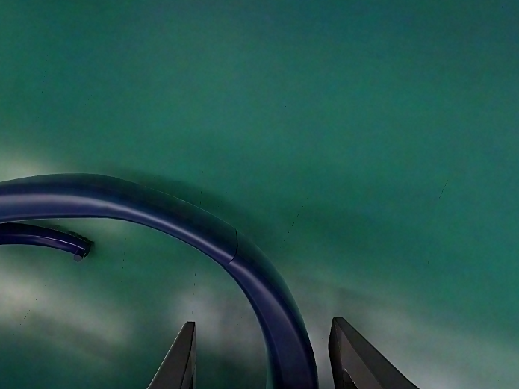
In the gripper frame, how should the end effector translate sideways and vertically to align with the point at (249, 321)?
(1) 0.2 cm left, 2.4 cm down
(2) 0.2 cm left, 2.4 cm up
1
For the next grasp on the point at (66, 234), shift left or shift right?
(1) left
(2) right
1
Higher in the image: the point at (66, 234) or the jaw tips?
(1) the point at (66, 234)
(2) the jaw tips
1
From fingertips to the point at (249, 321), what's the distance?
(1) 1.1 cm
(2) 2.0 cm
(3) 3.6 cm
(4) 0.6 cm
3
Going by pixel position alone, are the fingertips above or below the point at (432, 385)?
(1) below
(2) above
2
